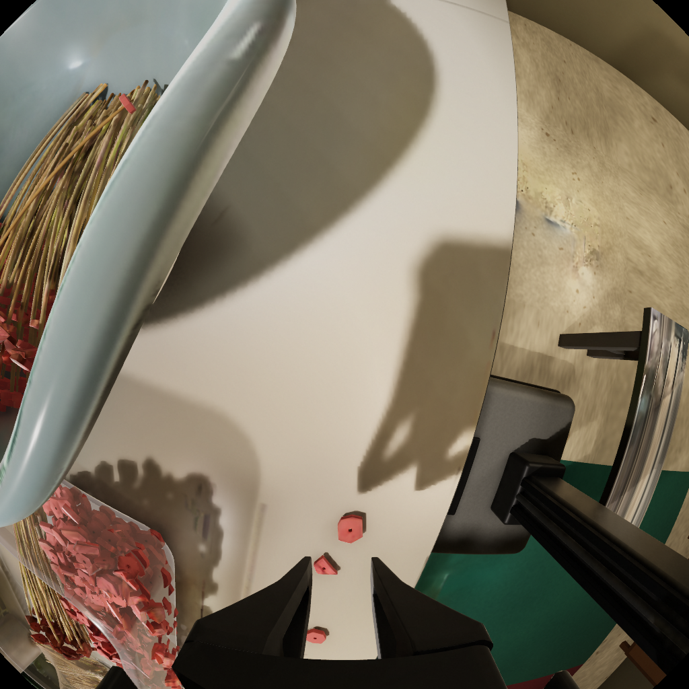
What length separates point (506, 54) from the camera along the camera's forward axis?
6.05 inches

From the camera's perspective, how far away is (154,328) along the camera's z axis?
15.5cm

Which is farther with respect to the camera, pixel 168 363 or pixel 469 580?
pixel 469 580

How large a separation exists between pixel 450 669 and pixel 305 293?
15.4 cm

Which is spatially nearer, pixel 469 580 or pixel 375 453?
pixel 375 453

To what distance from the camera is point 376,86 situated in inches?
6.06

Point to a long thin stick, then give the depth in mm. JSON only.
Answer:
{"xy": [118, 140], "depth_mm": 125}

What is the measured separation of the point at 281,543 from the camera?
15.5 centimetres

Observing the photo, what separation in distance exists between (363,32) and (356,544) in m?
0.342

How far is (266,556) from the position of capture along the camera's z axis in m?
0.155

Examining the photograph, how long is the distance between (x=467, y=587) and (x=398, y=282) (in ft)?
4.027

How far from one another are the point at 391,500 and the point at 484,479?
62.7cm

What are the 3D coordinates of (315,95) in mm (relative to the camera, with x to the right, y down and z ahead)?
(-18, -153, 154)

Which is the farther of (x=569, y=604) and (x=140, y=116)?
(x=569, y=604)

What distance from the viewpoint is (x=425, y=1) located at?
6.04 inches

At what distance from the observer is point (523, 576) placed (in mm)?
859

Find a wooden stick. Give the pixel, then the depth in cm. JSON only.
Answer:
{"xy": [92, 134], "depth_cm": 11.9}

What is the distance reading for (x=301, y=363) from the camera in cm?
15.5

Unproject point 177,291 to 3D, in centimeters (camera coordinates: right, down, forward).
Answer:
(-9.0, -2.9, 15.5)
